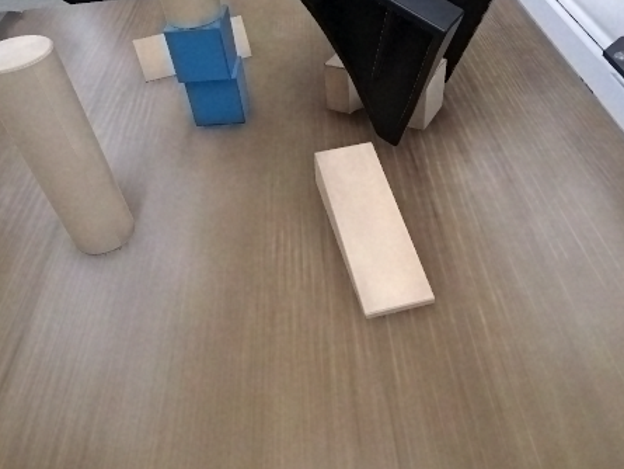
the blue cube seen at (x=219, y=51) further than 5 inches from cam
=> Yes
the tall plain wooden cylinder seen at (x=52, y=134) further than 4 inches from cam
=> Yes
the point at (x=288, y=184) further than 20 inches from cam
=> No
